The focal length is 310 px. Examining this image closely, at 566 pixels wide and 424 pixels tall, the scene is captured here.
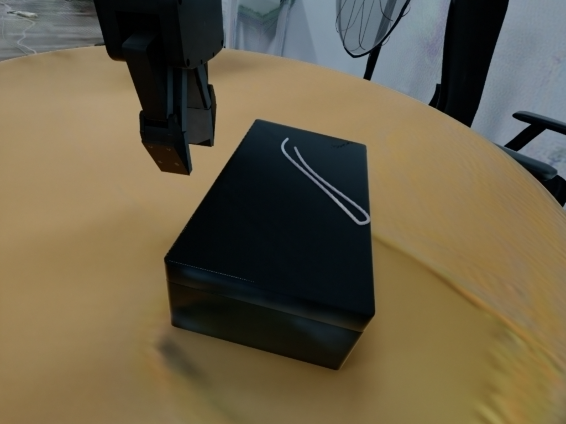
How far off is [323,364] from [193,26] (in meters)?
0.258

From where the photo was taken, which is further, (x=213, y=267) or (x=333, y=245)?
(x=333, y=245)

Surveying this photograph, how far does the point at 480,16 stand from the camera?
1125 millimetres

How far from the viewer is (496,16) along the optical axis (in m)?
1.191

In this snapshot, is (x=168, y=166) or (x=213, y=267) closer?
(x=213, y=267)

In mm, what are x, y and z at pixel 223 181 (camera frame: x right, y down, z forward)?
(-52, -26, 275)

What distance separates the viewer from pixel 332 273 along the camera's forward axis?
21.6 centimetres

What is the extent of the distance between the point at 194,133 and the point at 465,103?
133.2cm

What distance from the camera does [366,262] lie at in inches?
9.03

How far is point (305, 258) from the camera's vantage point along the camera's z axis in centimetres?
22.2

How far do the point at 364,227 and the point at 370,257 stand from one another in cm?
3.3

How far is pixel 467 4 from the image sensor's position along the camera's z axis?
101.5 cm

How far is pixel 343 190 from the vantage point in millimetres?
297

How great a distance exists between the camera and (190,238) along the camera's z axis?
0.716ft

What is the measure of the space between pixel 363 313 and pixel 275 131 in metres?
0.242

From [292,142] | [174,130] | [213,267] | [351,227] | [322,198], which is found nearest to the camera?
[213,267]

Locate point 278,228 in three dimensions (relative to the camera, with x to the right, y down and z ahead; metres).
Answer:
(-0.003, 0.013, 0.241)
